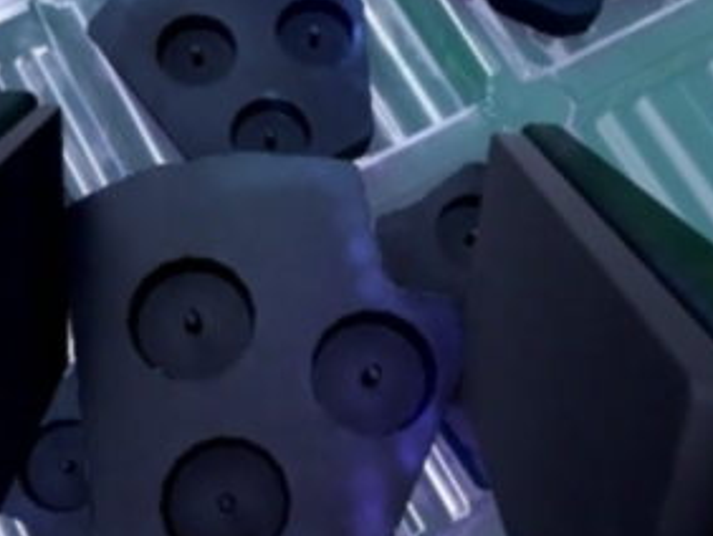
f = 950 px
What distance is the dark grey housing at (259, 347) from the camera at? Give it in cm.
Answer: 9.8 cm
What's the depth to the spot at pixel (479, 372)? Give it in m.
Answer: 0.093 m
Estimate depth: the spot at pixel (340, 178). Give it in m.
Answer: 0.105 m
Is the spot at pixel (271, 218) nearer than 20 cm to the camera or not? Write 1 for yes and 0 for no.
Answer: 1
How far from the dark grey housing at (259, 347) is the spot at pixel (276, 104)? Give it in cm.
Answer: 6.7 cm
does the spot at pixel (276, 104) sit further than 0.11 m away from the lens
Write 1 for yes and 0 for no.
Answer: 1
